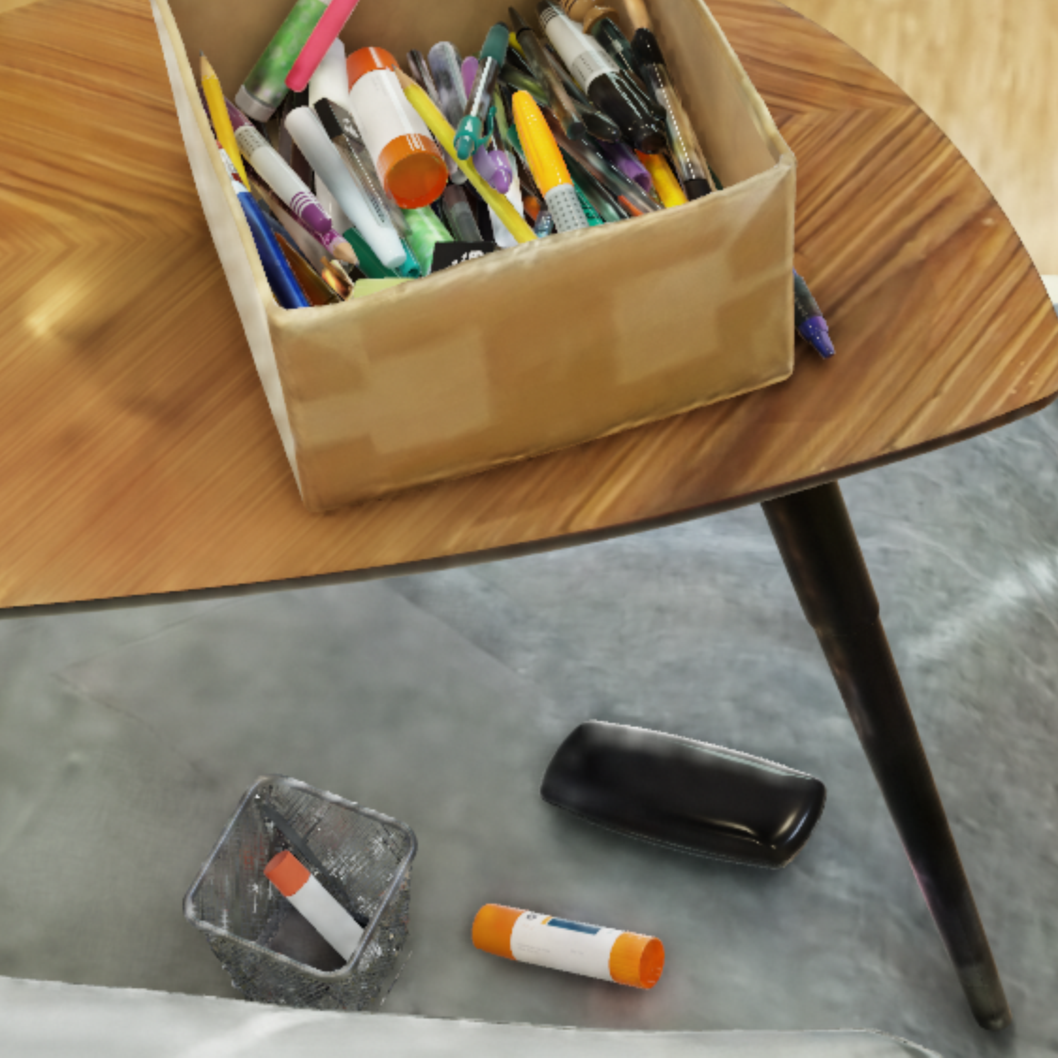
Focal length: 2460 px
estimated depth of the writing instrument seen at x=479, y=106	0.988 m
estimated depth of the pale marker seen at x=302, y=128	1.023 m
estimated depth of the black case seen at x=641, y=765	1.364 m
estimated depth of the wire mesh pen cup seen at x=288, y=942	1.348 m
true length of the black case seen at x=641, y=765	0.159 m
true width of the black case seen at x=641, y=765	0.063 m
